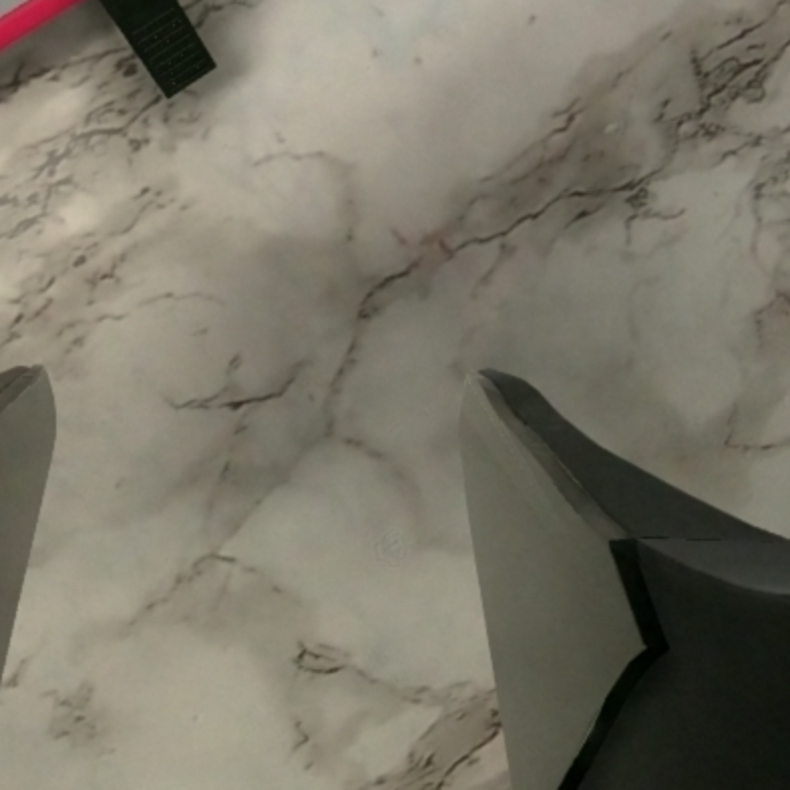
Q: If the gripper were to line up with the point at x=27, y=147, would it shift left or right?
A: left
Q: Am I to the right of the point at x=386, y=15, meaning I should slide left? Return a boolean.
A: false
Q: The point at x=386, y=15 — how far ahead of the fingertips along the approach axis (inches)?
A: 4.1 inches
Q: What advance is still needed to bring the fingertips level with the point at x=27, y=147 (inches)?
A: 3.1 inches
